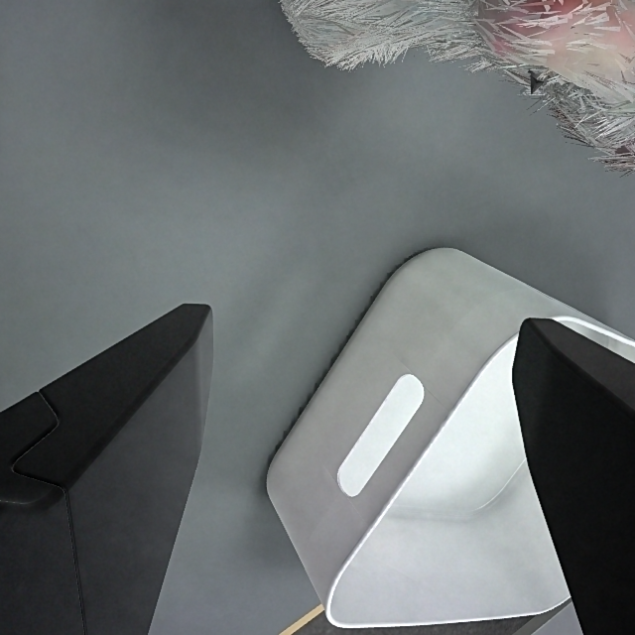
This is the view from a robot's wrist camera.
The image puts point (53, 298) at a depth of 0.320 m.
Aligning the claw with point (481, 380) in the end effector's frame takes 0.104 m to the right and 0.229 m down.
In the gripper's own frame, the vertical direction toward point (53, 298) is down.
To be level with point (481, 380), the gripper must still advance 0.346 m.
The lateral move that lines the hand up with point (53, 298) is 0.118 m to the left.
